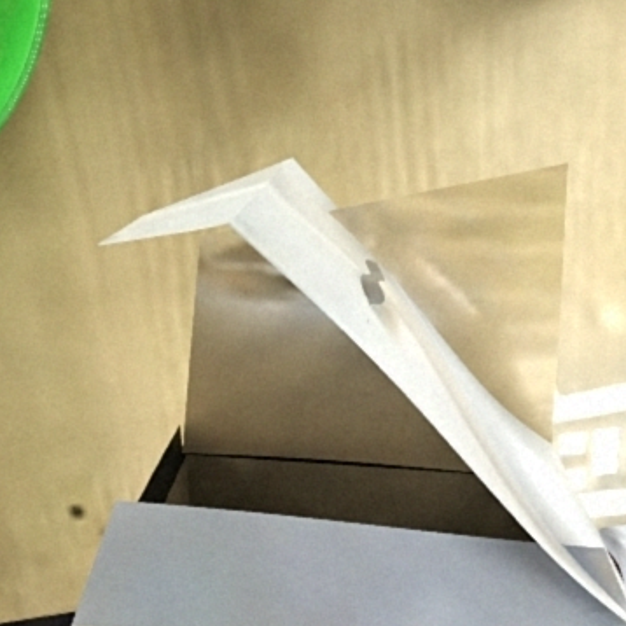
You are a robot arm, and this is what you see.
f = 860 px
Do you think pixel x=541, y=452 or pixel x=450, y=616 is closer to the camera?
Answer: Pixel x=450, y=616.
Which one is deeper in the image, pixel x=208, y=383 or pixel x=555, y=553?
Answer: Pixel x=208, y=383.
Distance of pixel x=233, y=525 from the lens?
Answer: 10 cm.
What's the camera depth reading for pixel x=296, y=576?
Answer: 10 cm.
Is the separation between pixel x=331, y=273 and the camera under 4.3 cm?
Answer: No.
